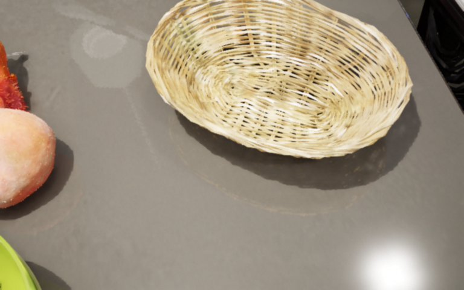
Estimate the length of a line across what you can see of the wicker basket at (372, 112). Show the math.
Physical span ~ 21.1 cm
Edge pixels: (151, 79), (410, 79)
Span in pixels = 410 - 151 = 259 px
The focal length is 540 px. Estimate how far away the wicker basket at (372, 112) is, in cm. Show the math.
Distance from the camera = focal length * physical span / span in pixels = 540 * 21.1 / 259 = 44.0 cm
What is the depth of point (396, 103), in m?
0.422
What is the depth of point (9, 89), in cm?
48.8
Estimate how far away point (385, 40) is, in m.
0.454
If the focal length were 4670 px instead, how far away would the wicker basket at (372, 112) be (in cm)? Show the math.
Distance from the camera = focal length * physical span / span in pixels = 4670 * 21.1 / 259 = 380.5 cm
